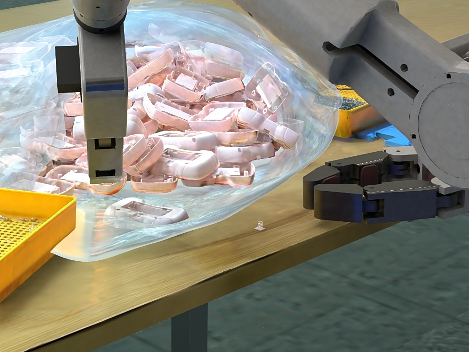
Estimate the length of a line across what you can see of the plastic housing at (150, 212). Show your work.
Physical span: about 8.4 cm
Opposite edges: (112, 204), (184, 220)
Span in the image = sqrt((184 - 112)^2 + (220 - 204)^2) = 74 px
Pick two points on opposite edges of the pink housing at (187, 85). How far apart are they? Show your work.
Physical span: about 5.7 cm
Opposite edges: (167, 76), (205, 93)
Span in the image = sqrt((205 - 167)^2 + (93 - 76)^2) = 42 px
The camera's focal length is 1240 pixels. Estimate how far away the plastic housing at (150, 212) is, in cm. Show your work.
Depth = focal length * physical span / span in the image = 1240 * 8.4 / 74 = 140.8 cm
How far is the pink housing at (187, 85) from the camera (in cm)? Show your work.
Depth = focal length * physical span / span in the image = 1240 * 5.7 / 42 = 168.3 cm
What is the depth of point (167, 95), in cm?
165.9
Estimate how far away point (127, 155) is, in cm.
143.1
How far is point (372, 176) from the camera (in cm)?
138.7
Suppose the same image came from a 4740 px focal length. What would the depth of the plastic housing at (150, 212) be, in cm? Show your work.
Depth = focal length * physical span / span in the image = 4740 * 8.4 / 74 = 538.1 cm
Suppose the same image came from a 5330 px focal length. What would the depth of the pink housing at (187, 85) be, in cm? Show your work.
Depth = focal length * physical span / span in the image = 5330 * 5.7 / 42 = 723.4 cm
